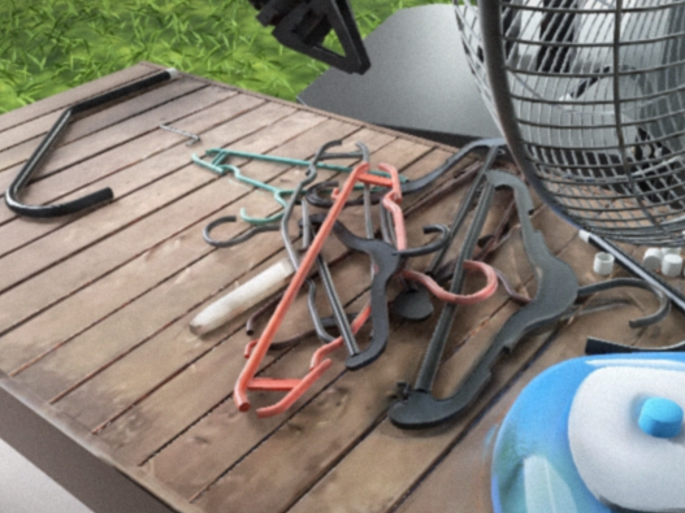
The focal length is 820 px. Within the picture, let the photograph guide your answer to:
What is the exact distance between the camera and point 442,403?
0.55 m

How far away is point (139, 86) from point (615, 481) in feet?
2.69

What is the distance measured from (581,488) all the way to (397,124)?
794 millimetres

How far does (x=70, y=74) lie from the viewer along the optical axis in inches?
95.76

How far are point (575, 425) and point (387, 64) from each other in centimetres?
100.2

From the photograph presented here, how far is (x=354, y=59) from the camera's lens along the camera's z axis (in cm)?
80.3

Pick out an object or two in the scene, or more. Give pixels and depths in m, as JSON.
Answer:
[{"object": "dark blue hanger", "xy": [415, 186], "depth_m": 0.796}, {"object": "long bent black tube", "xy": [70, 209], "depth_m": 0.781}, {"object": "coral hanger", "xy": [315, 373], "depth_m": 0.560}, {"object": "thick dark grey hanger", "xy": [429, 409], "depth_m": 0.543}]

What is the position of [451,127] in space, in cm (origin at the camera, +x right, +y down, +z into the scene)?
(15.1, -17.8, 114.7)

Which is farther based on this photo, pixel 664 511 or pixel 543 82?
pixel 543 82

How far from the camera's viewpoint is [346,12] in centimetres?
84.2

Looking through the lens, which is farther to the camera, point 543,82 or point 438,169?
point 543,82

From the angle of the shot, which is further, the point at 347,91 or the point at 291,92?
the point at 291,92

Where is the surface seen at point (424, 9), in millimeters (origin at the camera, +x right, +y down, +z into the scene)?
(161, -487, 1630)

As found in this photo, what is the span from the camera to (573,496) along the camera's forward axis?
43.0 centimetres

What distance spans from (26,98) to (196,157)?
5.094 ft

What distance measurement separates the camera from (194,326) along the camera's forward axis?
61.9 cm

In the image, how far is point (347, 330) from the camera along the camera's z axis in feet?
1.91

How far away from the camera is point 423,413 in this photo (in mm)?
540
